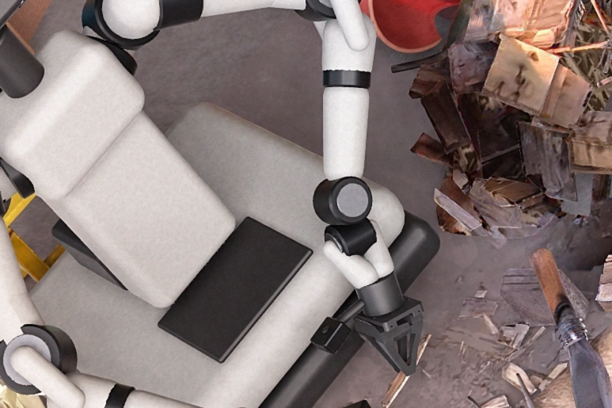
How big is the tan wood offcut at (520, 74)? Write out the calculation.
Actual size ≈ 9.1 cm
Endpoints: (509, 105), (532, 46)
Apparent size = √((532 - 509)² + (105 - 46)²) = 63 px
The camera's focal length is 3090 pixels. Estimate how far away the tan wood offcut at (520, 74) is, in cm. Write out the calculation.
Depth = focal length · actual size / apparent size = 3090 · 9.1 / 63 = 446.3 cm
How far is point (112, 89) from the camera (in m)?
4.018
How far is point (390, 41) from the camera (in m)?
4.619
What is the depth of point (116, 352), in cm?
426.7
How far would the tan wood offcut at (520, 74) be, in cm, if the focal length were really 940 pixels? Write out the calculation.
Depth = focal length · actual size / apparent size = 940 · 9.1 / 63 = 135.8 cm
